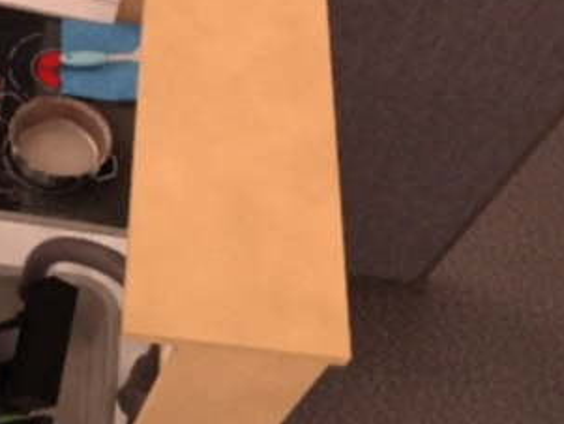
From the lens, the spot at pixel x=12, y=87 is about 1.058 metres away.
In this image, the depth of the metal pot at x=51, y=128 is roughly 1.043 metres.
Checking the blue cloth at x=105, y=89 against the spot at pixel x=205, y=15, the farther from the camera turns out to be the blue cloth at x=105, y=89.
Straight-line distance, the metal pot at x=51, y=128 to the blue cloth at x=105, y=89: 0.082 metres.
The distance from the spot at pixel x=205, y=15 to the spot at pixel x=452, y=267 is 1.437 metres.
